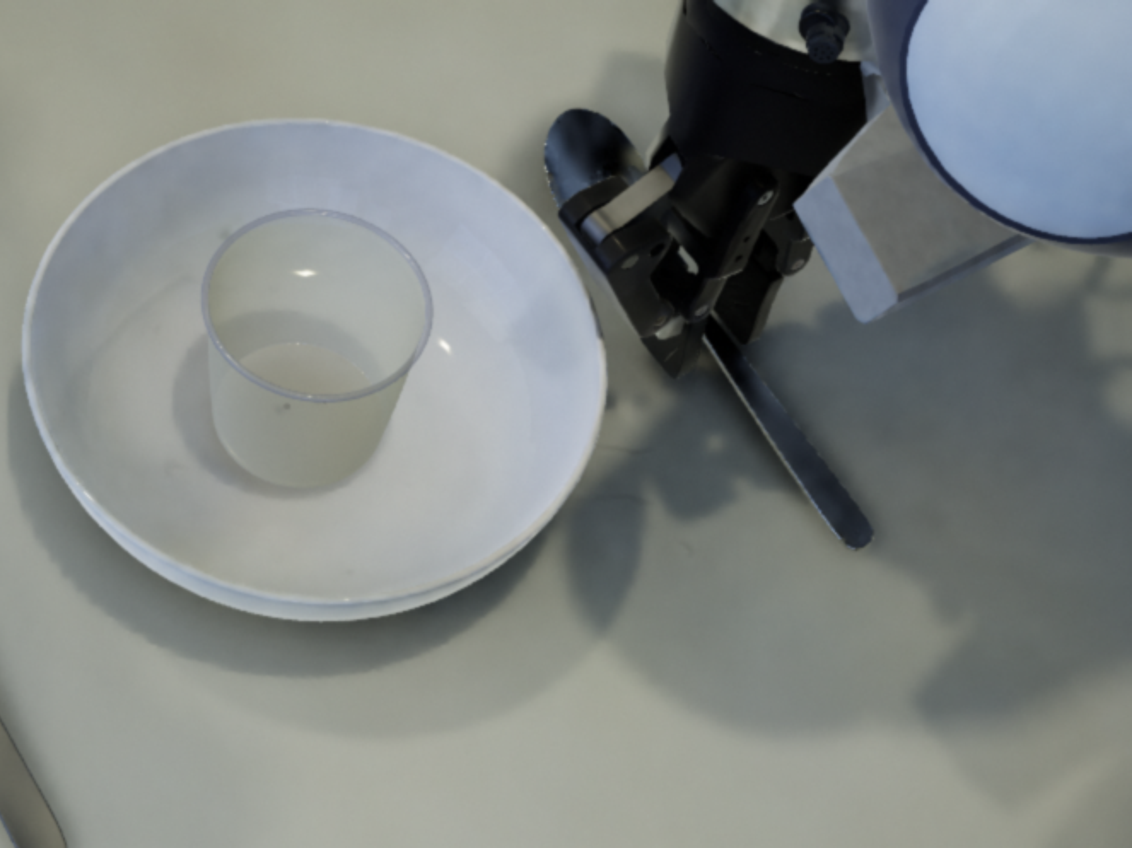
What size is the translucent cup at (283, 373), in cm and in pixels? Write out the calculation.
Physical span ≈ 8.6 cm
Opposite edges: (240, 465), (357, 218)
Apparent span = sqrt((357 - 240)^2 + (465 - 218)^2) = 273 px
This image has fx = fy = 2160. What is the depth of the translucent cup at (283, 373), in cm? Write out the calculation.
Depth = focal length * physical span / apparent span = 2160 * 8.6 / 273 = 68.0 cm
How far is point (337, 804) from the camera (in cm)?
64.8
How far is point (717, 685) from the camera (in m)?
0.687
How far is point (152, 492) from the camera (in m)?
0.676
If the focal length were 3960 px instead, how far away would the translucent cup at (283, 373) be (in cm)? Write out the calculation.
Depth = focal length * physical span / apparent span = 3960 * 8.6 / 273 = 124.7 cm
